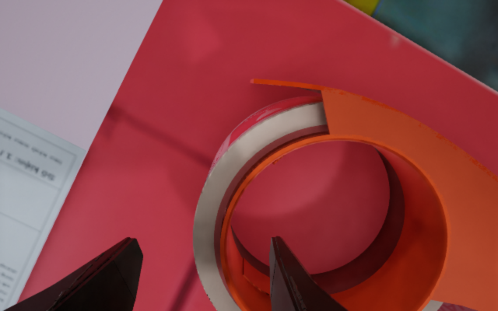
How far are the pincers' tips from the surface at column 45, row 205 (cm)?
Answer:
10.2 centimetres
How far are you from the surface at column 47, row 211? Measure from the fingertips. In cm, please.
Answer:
10.2 centimetres
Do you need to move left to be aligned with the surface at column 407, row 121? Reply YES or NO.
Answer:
NO
